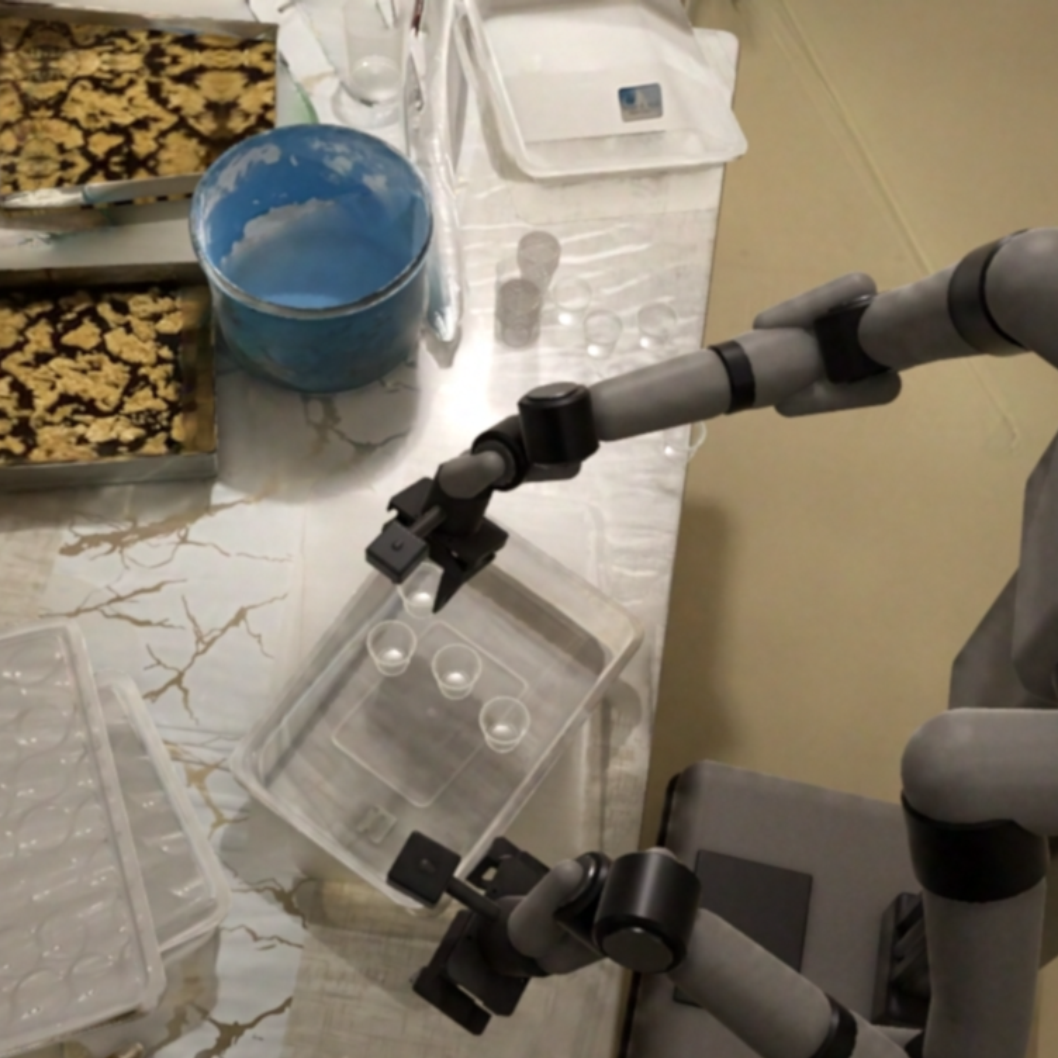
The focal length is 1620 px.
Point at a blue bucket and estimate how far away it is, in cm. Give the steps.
Location: (307, 310)
Endpoints: (279, 126), (369, 383)
Size in pixels = √((369 − 279)² + (383 − 126)²) = 272 px
Physical size ≈ 28.7 cm
Distance from the camera = focal length × physical size ÷ size in pixels = 1620 × 28.7 ÷ 272 = 170.9 cm
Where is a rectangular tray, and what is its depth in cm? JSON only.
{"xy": [154, 82], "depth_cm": 193.5}
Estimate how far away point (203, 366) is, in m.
1.74
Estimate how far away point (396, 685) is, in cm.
158.3
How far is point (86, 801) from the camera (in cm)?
138.5
